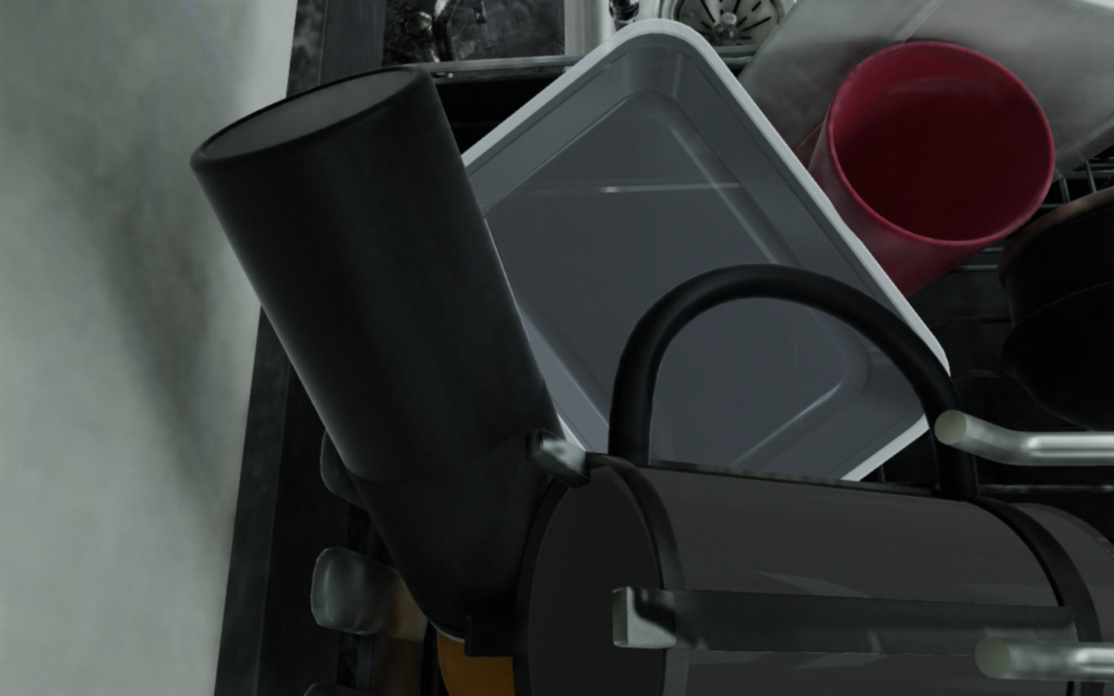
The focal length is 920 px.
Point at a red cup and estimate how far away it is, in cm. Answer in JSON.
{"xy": [888, 154], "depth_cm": 39.2}
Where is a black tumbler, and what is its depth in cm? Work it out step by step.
Location: (459, 503)
Edge pixels: (296, 93), (525, 538)
Apparent size = √((525 - 296)² + (538 - 93)²) = 500 px
True size ≈ 15.4 cm
Distance = focal length · true size / apparent size = 920 · 15.4 / 500 = 28.3 cm
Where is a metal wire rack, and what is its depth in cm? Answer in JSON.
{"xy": [1042, 451], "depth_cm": 11.8}
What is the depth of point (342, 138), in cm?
23.3
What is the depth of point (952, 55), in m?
0.33
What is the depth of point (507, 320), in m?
0.28
